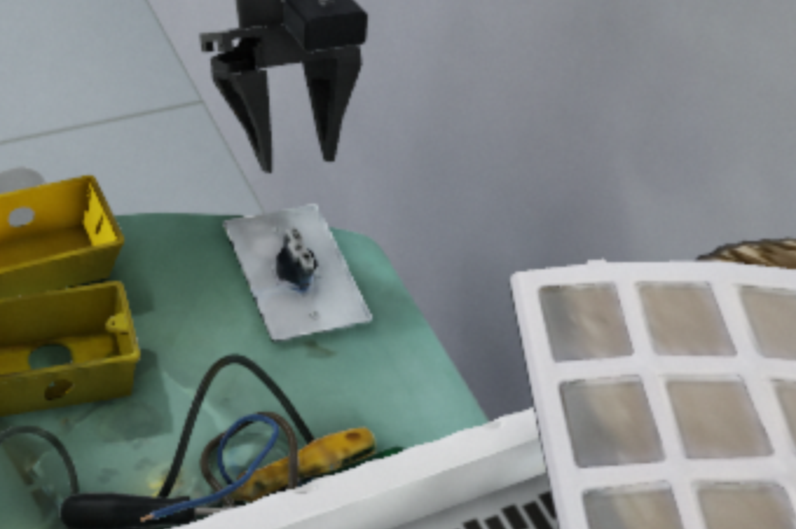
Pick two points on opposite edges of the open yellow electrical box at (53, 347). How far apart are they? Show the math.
Real span ≈ 7.6 cm
Edge pixels: (44, 292), (63, 407)
Span in the image = √((63 - 44)² + (407 - 292)²) = 117 px
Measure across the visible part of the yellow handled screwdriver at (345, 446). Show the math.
Real span ≈ 5.4 cm
Edge pixels: (297, 463), (374, 437)
Span in the image = √((374 - 297)² + (463 - 437)²) = 81 px
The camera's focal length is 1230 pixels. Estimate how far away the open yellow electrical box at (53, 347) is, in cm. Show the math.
Depth = focal length × real span / span in the image = 1230 × 7.6 / 117 = 79.9 cm
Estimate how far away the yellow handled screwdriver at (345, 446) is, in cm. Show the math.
Depth = focal length × real span / span in the image = 1230 × 5.4 / 81 = 82.0 cm
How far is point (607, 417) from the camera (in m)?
0.488
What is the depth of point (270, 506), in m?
0.482
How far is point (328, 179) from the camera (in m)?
1.742
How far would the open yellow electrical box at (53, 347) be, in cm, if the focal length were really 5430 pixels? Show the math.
Depth = focal length × real span / span in the image = 5430 × 7.6 / 117 = 352.7 cm
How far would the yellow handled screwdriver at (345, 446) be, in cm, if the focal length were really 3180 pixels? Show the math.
Depth = focal length × real span / span in the image = 3180 × 5.4 / 81 = 212.0 cm
